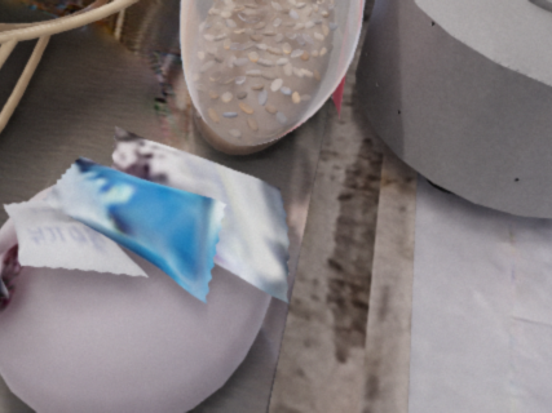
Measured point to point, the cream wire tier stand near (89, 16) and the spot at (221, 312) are 18.3 centimetres apart.
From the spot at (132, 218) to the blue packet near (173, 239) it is 1.8 centimetres.
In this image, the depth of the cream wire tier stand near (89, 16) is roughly 30.5 centimetres.
